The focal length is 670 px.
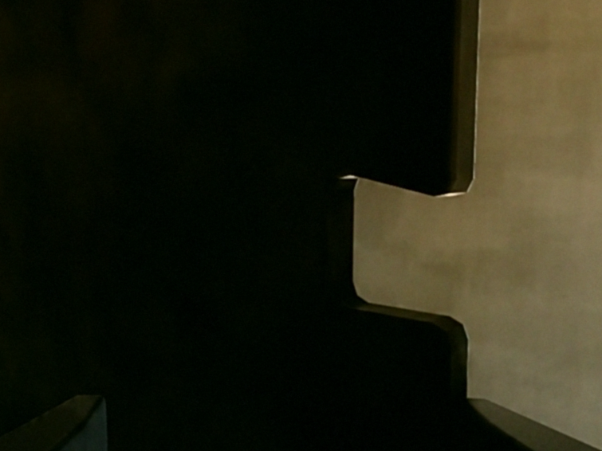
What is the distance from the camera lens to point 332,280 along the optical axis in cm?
11.4

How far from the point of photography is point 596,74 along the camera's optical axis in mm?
165

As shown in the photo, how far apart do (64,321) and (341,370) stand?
0.08m

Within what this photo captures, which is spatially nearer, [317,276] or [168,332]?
[317,276]

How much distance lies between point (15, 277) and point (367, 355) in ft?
0.36

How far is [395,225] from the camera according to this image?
0.20m

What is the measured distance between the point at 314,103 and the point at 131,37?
1.97 inches

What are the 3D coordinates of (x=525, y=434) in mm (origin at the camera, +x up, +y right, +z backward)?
(-27, 28, -88)

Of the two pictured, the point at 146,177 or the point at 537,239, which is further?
the point at 537,239

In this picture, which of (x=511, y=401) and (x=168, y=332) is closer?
(x=168, y=332)

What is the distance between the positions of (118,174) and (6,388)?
0.265 feet

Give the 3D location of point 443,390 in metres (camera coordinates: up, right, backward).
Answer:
(-0.024, 0.021, -0.102)

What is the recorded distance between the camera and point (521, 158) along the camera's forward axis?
176 mm

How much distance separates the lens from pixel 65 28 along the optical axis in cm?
15.3

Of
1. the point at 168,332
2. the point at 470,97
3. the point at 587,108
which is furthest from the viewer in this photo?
the point at 587,108

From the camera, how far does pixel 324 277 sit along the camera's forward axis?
113 millimetres

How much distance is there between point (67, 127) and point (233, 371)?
72 mm

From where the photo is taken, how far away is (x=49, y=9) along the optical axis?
157 millimetres

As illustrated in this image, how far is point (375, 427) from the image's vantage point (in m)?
0.11

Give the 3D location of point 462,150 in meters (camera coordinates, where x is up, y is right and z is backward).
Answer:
(0.011, 0.023, -0.100)

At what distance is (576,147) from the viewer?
168 millimetres

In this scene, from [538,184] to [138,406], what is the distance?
0.361 ft

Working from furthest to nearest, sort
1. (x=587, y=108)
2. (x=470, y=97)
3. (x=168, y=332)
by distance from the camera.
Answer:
(x=587, y=108) > (x=168, y=332) > (x=470, y=97)
